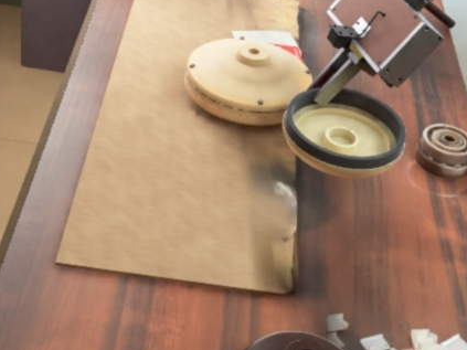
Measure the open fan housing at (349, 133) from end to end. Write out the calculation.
Physical span ≈ 15.3 cm
Edges: (283, 117), (405, 147)
Span in the image = √((405 - 283)² + (147 - 117)²) = 126 px
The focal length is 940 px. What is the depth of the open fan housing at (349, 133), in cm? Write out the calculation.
Depth = focal length · physical span / span in the image = 940 · 15.3 / 126 = 114.1 cm
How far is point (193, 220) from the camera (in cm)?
113.7
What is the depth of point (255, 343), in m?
0.958
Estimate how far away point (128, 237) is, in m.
1.096
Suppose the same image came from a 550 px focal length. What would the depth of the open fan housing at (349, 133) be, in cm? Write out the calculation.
Depth = focal length · physical span / span in the image = 550 · 15.3 / 126 = 66.8 cm
